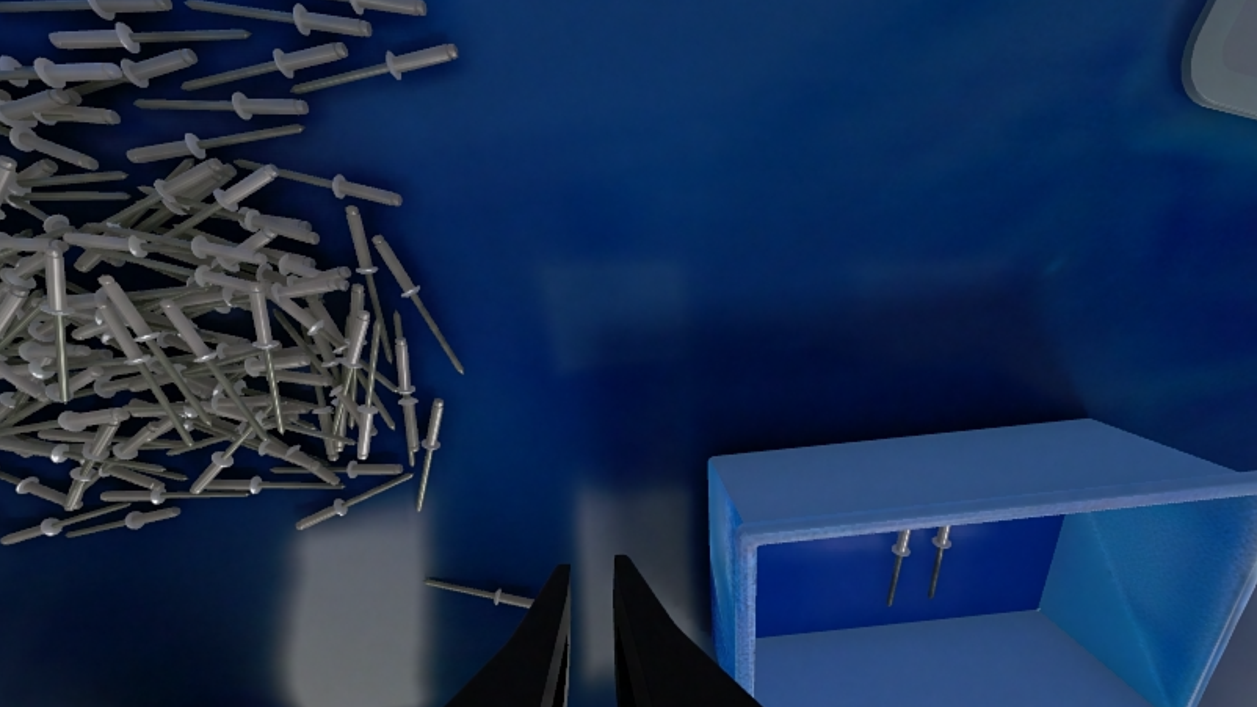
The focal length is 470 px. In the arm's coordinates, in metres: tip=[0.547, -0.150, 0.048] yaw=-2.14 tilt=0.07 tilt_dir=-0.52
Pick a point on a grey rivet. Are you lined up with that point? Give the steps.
Grey rivet: at (61, 102)
Spot straight below the gripper: (592, 465)
Error right in the picture: about -0.132 m
Error up in the picture: about 0.104 m
Picture right, in the arm's axes = (cos(yaw), sin(yaw)) = (cos(-2.14), sin(-2.14)) = (-0.539, -0.842)
Picture up, in the arm's axes = (-sin(yaw), cos(yaw)) = (0.842, -0.539)
Move = error right * picture right + error up * picture up = -0.132 * (-0.539, -0.842) + 0.104 * (0.842, -0.539) = (0.159, 0.055) m
Goal = tip + move = (0.547, -0.150) + (0.159, 0.055) = (0.706, -0.095) m
Length of the move = sqrt(0.159^2 + 0.055^2) = 0.168 m
Lined up (within 0.02 m)? 0.168 >= 0.02, so no
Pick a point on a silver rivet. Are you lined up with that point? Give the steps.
Silver rivet: at (54, 264)
Spot straight below the gripper: (592, 465)
Error right in the picture: about -0.142 m
Error up in the picture: about 0.066 m
Picture right, in the arm's axes = (cos(yaw), sin(yaw)) = (cos(-2.14), sin(-2.14)) = (-0.539, -0.842)
Picture up, in the arm's axes = (-sin(yaw), cos(yaw)) = (0.842, -0.539)
Move = error right * picture right + error up * picture up = -0.142 * (-0.539, -0.842) + 0.066 * (0.842, -0.539) = (0.132, 0.084) m
Goal = tip + move = (0.547, -0.150) + (0.132, 0.084) = (0.679, -0.066) m
Length of the move = sqrt(0.132^2 + 0.084^2) = 0.156 m
Lined up (within 0.02 m)? 0.156 >= 0.02, so no
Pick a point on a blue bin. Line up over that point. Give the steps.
Blue bin: at (1127, 594)
Spot straight below the gripper: (592, 465)
Error right in the picture: about 0.184 m
Error up in the picture: about -0.034 m
Picture right, in the arm's axes = (cos(yaw), sin(yaw)) = (cos(-2.14), sin(-2.14)) = (-0.539, -0.842)
Picture up, in the arm's axes = (-sin(yaw), cos(yaw)) = (0.842, -0.539)
Move = error right * picture right + error up * picture up = 0.184 * (-0.539, -0.842) + (-0.034) * (0.842, -0.539) = (-0.128, -0.137) m
Goal = tip + move = (0.547, -0.150) + (-0.128, -0.137) = (0.419, -0.287) m
Length of the move = sqrt((-0.128)^2 + (-0.137)^2) = 0.187 m
Lined up already (within 0.02 m)? 0.187 >= 0.02, so no
